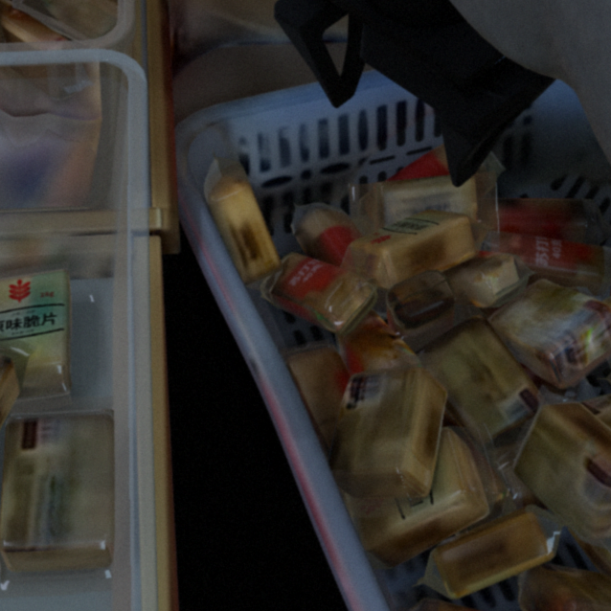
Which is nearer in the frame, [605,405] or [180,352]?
[605,405]

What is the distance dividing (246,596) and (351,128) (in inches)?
12.47

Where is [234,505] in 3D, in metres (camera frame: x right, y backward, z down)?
(-0.043, -0.682, 0.120)

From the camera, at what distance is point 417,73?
50.3 centimetres

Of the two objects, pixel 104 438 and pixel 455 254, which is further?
pixel 455 254

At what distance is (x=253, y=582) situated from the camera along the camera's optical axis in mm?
652

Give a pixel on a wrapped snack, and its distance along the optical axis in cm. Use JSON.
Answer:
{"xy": [407, 405], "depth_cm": 61.2}

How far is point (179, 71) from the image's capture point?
31.09 inches

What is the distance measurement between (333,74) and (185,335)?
24.4 centimetres

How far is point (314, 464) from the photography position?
57.0 cm

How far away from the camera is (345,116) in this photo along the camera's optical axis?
0.761 m

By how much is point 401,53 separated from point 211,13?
29.0 centimetres

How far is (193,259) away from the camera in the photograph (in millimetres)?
799

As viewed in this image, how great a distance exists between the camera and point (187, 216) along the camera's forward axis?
2.212 feet

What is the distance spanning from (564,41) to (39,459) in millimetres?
328

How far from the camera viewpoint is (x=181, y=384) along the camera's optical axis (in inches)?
28.85

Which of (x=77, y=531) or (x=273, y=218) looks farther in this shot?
(x=273, y=218)

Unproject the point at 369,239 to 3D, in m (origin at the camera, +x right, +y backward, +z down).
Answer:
(0.040, -0.721, -0.042)
